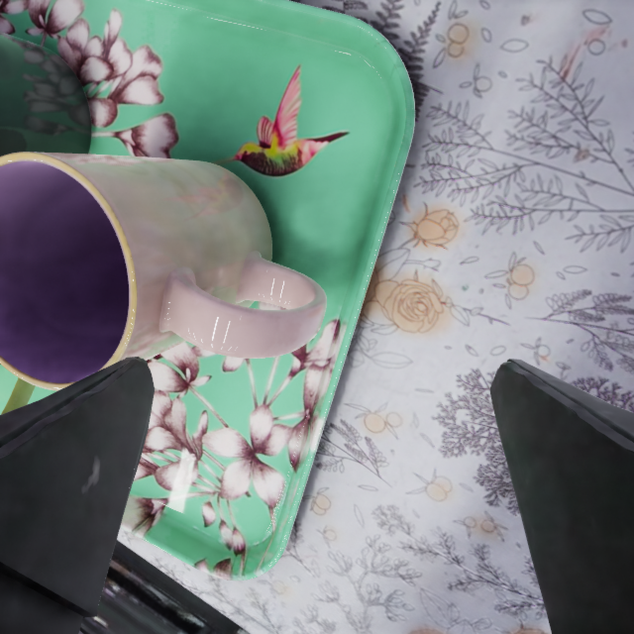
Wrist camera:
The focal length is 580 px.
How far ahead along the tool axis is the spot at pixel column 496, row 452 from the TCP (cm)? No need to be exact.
5 centimetres
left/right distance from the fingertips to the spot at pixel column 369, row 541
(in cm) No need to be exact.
3 centimetres to the right
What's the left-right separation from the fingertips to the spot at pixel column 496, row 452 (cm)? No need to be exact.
9 centimetres to the right
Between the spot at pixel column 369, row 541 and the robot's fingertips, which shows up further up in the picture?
The robot's fingertips
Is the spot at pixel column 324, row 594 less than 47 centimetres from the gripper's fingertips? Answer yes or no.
Yes
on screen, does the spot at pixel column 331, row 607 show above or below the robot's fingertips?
Below
